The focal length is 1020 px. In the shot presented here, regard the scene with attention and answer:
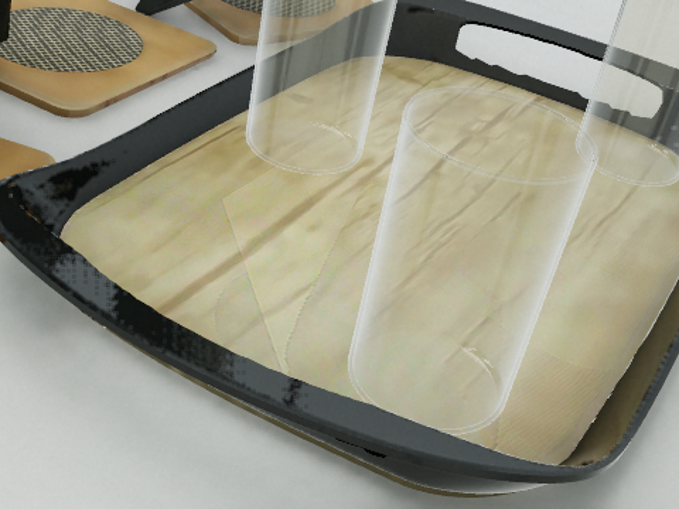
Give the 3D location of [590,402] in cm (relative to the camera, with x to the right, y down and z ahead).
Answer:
(10.5, 6.2, 43.3)

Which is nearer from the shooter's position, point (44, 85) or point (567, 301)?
point (567, 301)

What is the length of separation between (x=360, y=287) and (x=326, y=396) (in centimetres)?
12.6

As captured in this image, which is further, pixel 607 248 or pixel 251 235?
pixel 607 248

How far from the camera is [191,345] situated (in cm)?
35.7

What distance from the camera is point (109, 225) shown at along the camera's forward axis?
477 mm

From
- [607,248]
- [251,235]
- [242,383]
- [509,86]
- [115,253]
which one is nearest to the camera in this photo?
[242,383]

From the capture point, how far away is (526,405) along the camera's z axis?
1.389 feet

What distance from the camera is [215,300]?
0.444 meters

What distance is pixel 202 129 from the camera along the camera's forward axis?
1.871ft

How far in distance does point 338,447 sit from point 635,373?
0.475 feet

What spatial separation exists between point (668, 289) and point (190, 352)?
27.5 cm

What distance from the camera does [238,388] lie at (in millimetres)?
339

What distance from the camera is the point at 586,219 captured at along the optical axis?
566mm

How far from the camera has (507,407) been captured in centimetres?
41.9

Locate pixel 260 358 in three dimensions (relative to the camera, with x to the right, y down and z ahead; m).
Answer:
(-0.032, 0.043, 0.417)

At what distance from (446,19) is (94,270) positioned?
407 mm
